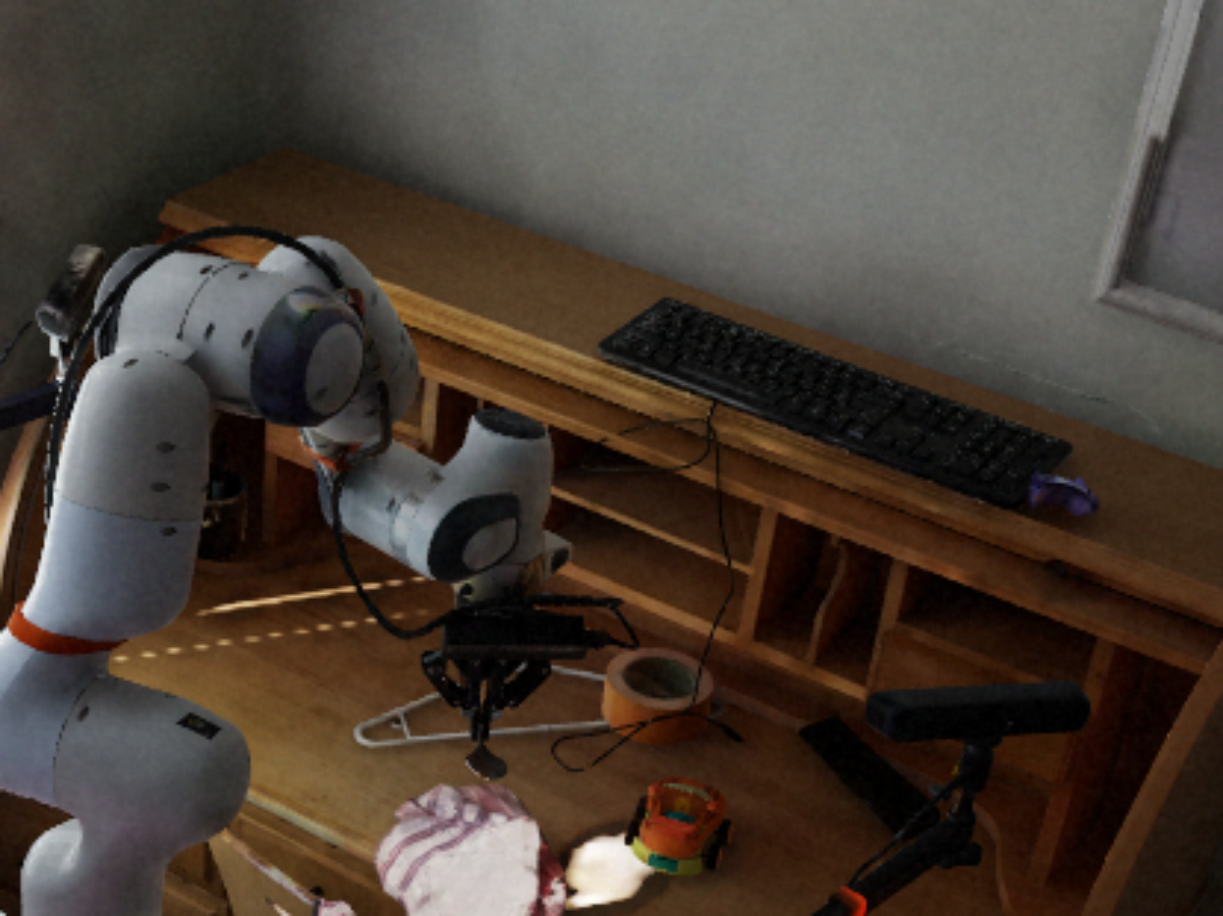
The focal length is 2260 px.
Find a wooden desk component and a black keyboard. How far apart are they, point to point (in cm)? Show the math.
Wooden desk component: pixel (1180, 640), depth ≈ 198.7 cm
Black keyboard: pixel (976, 440), depth ≈ 211.1 cm
Difference in the image plane ≈ 24.5 cm
Depth difference = 211.1 − 198.7 = 12.4 cm
Straight-line distance = √(difference in the image plane² + depth difference²) = √(24.5² + 12.4²) = 27.5 cm
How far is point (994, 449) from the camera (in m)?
2.104
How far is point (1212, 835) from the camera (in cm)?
223.5
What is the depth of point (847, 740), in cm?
241.2
